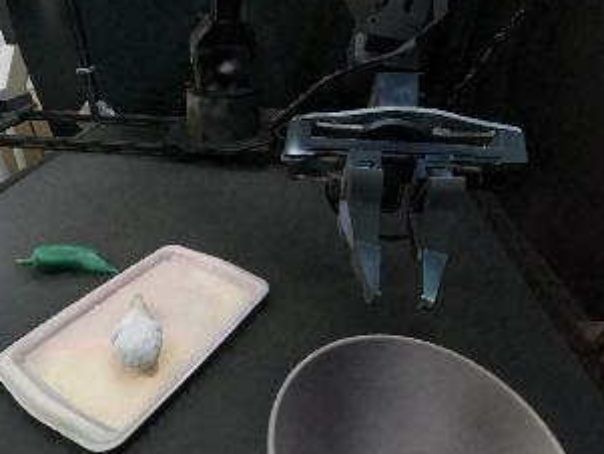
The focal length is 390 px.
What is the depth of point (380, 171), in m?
0.23
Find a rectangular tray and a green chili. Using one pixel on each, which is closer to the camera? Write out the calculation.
Rectangular tray: pixel (73, 350), depth ≈ 34.0 cm
Green chili: pixel (77, 254), depth ≈ 42.4 cm
Compare the depths: 34.0 < 42.4
Closer to the camera: rectangular tray
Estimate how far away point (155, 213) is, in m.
0.54
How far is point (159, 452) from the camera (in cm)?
26.9
